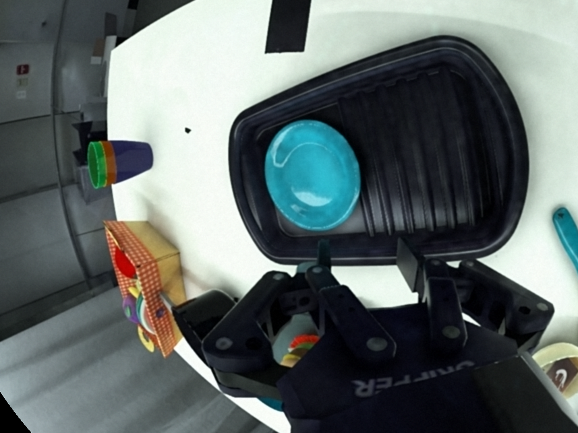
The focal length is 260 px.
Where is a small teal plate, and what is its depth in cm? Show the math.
Pixel: (301, 159)
Opposite edges: (287, 125), (338, 225)
Size in the image = sqrt((338 - 287)**2 + (225 - 125)**2) = 112 px
True size ~ 9.8 cm
Distance = focal length * true size / size in the image = 260 * 9.8 / 112 = 22.8 cm
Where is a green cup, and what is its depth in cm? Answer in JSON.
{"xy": [94, 163], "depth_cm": 34.5}
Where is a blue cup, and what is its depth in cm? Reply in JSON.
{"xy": [136, 163], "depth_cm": 36.8}
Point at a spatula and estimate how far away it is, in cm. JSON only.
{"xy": [566, 229], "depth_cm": 12.5}
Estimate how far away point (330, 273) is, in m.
0.117
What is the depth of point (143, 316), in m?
0.361
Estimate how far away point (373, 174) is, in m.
0.206
